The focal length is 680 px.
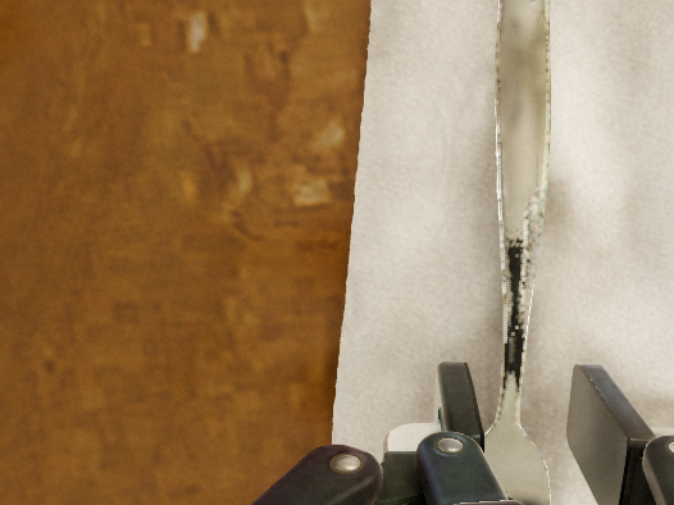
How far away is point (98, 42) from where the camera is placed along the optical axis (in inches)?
7.34

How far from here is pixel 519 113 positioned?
0.17 m

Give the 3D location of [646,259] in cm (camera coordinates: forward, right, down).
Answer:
(17.6, 8.3, 0.2)

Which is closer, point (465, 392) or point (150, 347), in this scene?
point (465, 392)

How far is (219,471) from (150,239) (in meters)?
0.07

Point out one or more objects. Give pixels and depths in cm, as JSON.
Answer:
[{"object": "silver fork", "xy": [519, 46], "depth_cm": 17.4}]

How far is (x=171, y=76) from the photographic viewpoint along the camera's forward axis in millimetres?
185

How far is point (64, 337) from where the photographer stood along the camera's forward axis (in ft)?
0.62

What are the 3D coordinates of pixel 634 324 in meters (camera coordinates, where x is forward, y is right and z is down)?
(0.176, 0.080, 0.019)

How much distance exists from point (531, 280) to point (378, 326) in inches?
1.63

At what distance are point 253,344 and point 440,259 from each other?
5.5 cm

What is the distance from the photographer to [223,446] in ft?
0.61

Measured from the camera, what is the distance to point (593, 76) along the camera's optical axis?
17.7 cm

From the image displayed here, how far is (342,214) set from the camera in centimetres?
18.3

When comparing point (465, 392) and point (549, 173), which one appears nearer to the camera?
point (465, 392)

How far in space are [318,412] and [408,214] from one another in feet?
0.19

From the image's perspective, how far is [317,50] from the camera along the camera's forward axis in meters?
0.18
